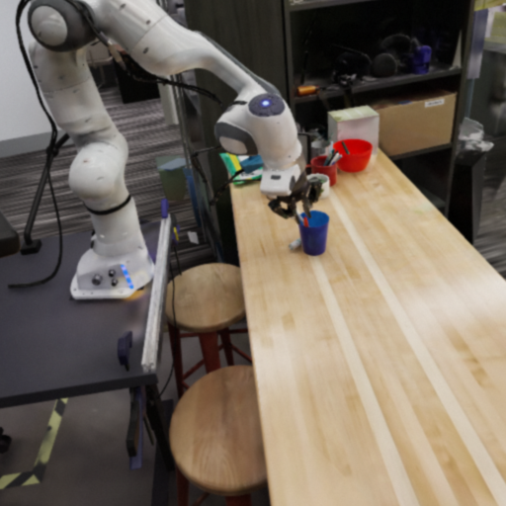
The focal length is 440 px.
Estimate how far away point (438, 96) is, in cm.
215.9
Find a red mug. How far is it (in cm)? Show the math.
Pixel: (328, 171)
Edge pixels: (313, 158), (336, 176)
Span in the image = sqrt((336 - 313)^2 + (176 - 158)^2) = 29 px
True span: about 10.0 cm
Distance = focal length * true span / span in the image = 440 * 10.0 / 29 = 151.7 cm
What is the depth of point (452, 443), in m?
0.685
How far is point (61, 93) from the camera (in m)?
0.902
